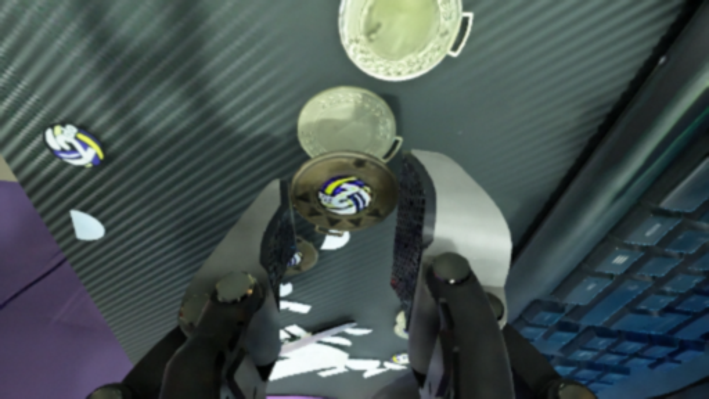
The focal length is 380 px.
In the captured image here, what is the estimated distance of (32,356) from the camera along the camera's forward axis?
35.58 inches

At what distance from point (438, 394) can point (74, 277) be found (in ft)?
4.158

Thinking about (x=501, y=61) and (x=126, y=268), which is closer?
(x=501, y=61)

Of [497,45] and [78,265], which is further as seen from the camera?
[78,265]

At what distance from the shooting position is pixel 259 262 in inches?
3.84

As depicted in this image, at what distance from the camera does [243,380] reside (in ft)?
0.246

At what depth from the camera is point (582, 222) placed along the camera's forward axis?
171 millimetres

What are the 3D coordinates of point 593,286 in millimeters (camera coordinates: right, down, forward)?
(121, 44, 194)

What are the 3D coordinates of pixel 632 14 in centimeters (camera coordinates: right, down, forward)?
(8.5, -5.7, 11.7)

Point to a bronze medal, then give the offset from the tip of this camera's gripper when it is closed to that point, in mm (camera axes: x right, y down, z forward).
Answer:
[356, 186], offset (4, 1, -3)

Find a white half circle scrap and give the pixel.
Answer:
(89, 230)

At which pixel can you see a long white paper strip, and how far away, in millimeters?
(290,363), 299 millimeters

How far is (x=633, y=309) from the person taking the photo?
20.8cm

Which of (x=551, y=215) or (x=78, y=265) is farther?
(x=78, y=265)

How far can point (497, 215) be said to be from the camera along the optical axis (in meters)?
0.085

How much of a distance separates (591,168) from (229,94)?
0.142 m

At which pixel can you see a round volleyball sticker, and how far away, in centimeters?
(57, 136), 14.4 centimeters

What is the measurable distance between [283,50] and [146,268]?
15.2 centimetres

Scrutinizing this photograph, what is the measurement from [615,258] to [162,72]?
0.669 feet

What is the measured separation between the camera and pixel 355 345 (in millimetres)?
285

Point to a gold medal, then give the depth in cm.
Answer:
(375, 130), 14.4 cm

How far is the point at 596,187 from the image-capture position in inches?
6.22
